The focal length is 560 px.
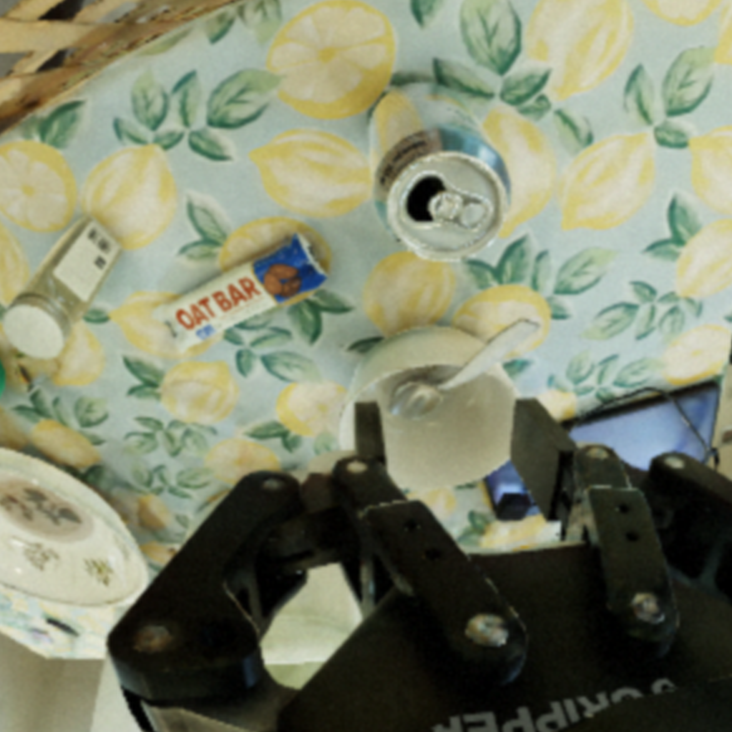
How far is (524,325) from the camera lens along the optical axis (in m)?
0.32

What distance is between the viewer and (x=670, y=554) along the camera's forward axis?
11.9cm

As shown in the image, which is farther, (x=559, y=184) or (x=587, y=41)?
(x=559, y=184)

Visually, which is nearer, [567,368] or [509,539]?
[567,368]

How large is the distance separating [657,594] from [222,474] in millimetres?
531

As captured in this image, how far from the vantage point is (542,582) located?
0.284ft

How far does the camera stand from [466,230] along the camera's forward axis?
0.25 m

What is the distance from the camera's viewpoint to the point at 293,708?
6.5 centimetres

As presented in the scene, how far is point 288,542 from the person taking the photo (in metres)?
0.12

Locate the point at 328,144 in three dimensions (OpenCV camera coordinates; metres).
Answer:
(-0.024, -0.142, 0.340)

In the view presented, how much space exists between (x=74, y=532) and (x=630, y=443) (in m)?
0.66

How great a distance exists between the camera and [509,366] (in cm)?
46.6

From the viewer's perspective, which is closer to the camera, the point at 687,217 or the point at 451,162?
the point at 451,162

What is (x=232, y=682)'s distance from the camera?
0.229ft

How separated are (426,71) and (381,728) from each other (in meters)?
0.34

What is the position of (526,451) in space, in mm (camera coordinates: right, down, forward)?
(46, 24, 155)

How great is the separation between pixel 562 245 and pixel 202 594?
0.37 metres
